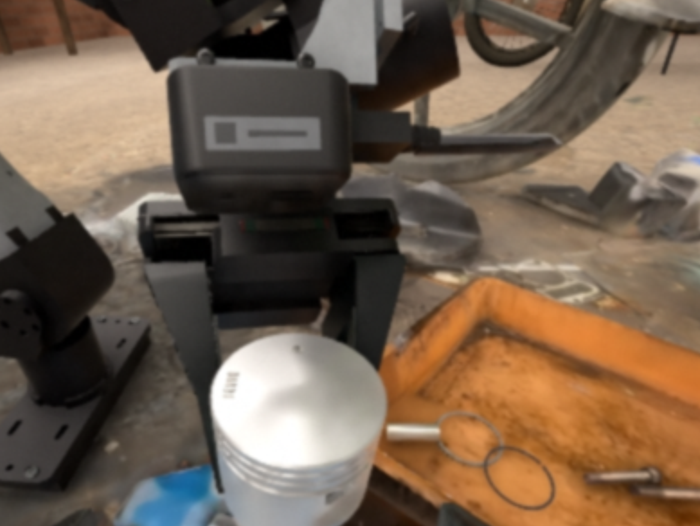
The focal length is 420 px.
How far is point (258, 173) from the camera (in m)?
0.093
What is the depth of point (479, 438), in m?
0.358
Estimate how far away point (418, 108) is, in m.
0.765
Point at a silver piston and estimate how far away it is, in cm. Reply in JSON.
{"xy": [312, 427], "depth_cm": 11.6}
